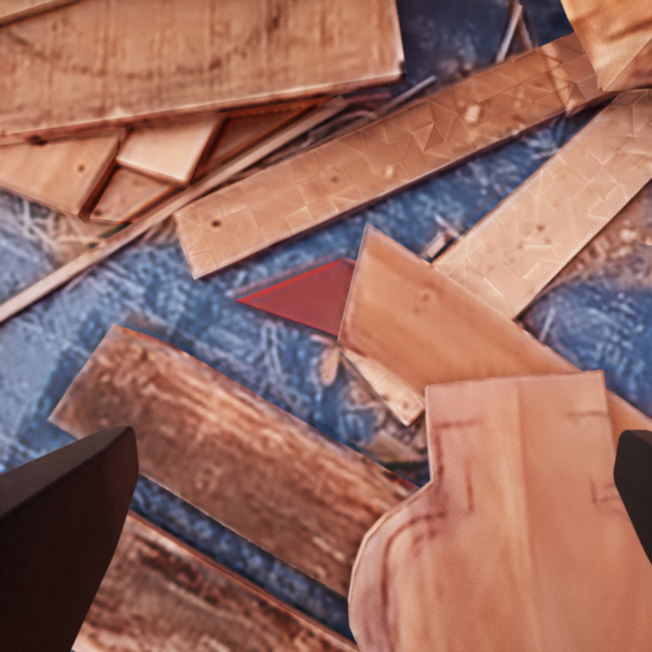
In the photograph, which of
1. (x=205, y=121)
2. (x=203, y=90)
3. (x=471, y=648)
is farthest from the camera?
(x=205, y=121)

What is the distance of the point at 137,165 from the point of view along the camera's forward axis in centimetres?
27.7

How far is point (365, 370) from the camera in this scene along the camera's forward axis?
0.275 metres

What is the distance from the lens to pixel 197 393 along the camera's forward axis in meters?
0.260

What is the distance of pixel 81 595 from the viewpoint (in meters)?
0.090

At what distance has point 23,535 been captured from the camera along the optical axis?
76 mm

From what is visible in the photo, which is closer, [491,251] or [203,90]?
[203,90]

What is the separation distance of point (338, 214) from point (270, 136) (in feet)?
0.167

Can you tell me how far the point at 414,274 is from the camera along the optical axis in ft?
0.906

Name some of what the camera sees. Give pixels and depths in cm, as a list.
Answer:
- weathered slat (270, 495): 25.5 cm
- thin wooden stick (242, 163): 28.7 cm

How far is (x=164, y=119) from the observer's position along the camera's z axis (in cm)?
26.7

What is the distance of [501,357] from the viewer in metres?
0.272

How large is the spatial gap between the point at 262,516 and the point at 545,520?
11.4cm

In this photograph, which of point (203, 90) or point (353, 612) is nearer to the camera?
point (353, 612)

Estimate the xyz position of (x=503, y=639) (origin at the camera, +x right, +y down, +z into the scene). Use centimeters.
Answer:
(6.8, 12.1, 23.9)

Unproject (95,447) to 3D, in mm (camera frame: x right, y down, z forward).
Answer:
(-36, 19, 96)

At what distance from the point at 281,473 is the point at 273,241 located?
102 millimetres

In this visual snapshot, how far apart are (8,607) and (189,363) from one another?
0.626ft
